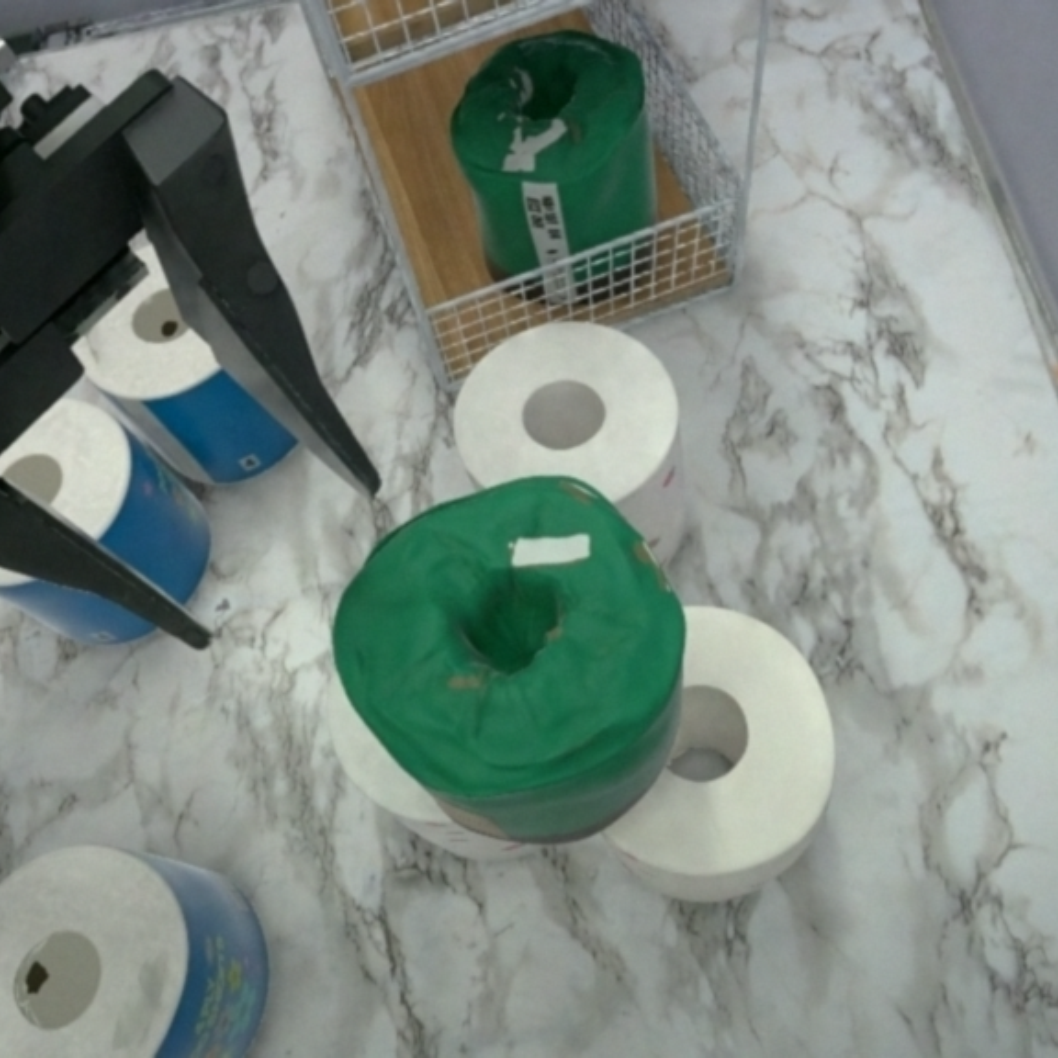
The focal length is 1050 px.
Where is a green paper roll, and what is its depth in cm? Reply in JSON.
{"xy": [493, 697], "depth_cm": 32.4}
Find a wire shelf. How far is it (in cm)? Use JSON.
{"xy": [405, 98], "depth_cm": 75.6}
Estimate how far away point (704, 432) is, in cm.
62.0
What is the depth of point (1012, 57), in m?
0.62
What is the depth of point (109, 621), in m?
0.59
